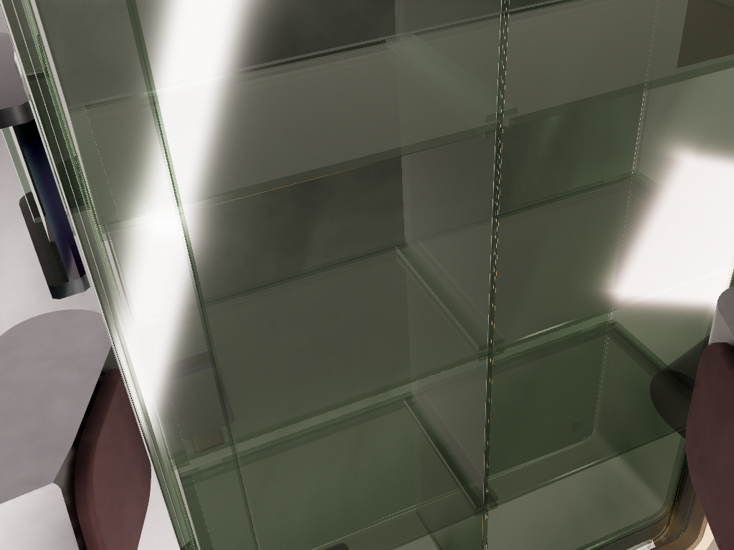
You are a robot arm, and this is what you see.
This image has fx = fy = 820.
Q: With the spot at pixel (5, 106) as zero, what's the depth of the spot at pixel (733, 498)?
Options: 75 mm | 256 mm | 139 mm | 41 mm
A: 41 mm
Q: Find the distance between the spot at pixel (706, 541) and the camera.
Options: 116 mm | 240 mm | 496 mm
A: 496 mm
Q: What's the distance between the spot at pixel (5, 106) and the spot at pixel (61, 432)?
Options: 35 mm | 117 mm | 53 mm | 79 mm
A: 53 mm
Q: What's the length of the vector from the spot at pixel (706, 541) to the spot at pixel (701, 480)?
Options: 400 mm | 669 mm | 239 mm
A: 400 mm
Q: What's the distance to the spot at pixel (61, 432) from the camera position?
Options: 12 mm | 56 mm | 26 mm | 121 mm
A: 121 mm
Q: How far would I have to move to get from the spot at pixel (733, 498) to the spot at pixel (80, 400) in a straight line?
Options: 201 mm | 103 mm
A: 103 mm
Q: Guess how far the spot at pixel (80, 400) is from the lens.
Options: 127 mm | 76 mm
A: 127 mm
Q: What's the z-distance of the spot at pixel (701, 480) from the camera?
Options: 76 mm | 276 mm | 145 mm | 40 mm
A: 145 mm
